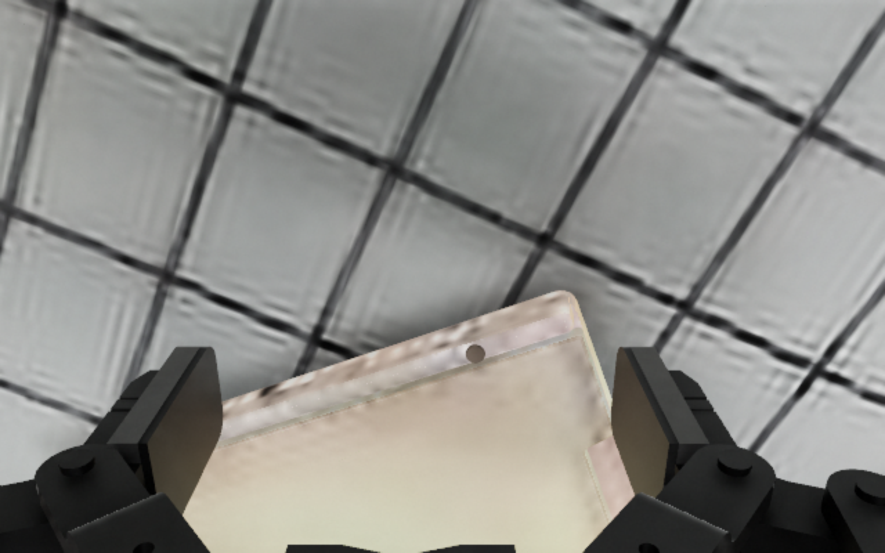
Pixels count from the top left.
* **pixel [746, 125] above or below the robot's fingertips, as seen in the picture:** Above.
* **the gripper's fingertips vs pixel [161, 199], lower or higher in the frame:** Lower.
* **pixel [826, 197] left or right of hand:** Right.
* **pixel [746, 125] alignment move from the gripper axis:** Right by 2.8 inches, up by 2.1 inches.
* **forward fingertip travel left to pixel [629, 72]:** 0.6 inches.
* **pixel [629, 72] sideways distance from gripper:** Right by 1.8 inches.
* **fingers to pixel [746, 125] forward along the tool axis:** 0.5 inches.
